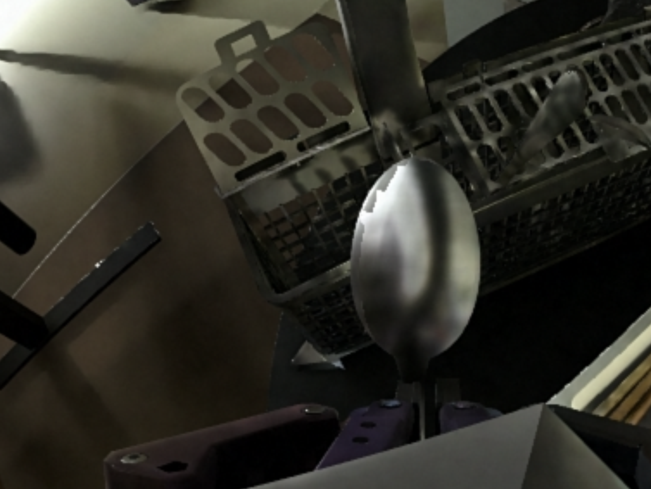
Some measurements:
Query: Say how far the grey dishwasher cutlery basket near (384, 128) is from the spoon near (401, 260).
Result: Around 17.1cm, point to point.
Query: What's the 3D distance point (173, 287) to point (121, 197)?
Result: approx 41.8cm
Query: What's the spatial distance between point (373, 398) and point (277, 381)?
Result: About 7.6cm.
